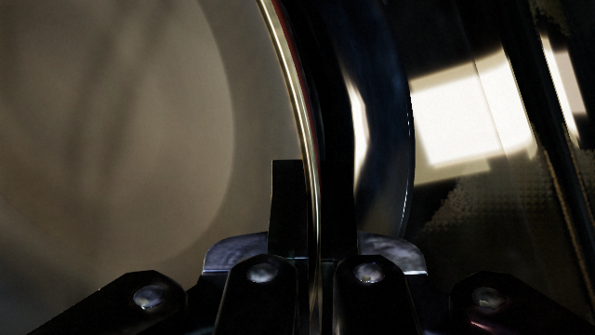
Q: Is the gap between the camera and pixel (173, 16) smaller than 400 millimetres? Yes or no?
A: Yes
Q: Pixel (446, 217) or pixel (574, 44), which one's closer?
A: Pixel (574, 44)
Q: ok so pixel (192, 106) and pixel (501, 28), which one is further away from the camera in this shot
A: Pixel (192, 106)
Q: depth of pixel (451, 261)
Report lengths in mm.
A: Roughly 194 millimetres
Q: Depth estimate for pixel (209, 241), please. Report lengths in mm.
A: Roughly 211 millimetres
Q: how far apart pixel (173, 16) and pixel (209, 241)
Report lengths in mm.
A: Roughly 68 millimetres
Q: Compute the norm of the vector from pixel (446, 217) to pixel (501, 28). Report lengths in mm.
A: Roughly 53 millimetres
